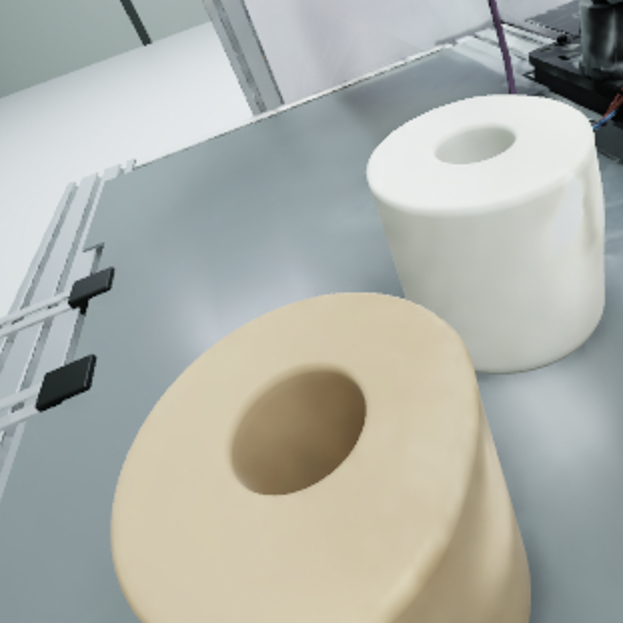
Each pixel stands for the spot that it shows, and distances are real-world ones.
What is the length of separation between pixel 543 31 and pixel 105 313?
1.884 ft

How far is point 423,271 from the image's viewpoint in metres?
0.23

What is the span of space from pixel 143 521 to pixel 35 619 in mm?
160

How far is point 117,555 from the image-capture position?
0.474ft

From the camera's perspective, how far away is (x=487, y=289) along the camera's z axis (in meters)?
0.22

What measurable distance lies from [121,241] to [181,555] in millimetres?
428

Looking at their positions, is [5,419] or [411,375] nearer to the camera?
[411,375]

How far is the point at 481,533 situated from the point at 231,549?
0.195 ft

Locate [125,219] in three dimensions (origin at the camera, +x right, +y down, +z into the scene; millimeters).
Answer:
(-180, -101, 555)

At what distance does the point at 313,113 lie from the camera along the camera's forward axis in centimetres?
60.3

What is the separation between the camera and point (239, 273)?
40.9 centimetres

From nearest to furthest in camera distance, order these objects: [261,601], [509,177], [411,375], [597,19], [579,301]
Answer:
[261,601] → [411,375] → [509,177] → [579,301] → [597,19]

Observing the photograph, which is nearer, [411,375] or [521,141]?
[411,375]

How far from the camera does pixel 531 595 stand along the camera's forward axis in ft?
0.63

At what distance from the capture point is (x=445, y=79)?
549mm

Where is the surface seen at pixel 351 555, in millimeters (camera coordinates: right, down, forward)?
(10, 50, 121)

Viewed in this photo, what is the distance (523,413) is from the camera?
9.45 inches
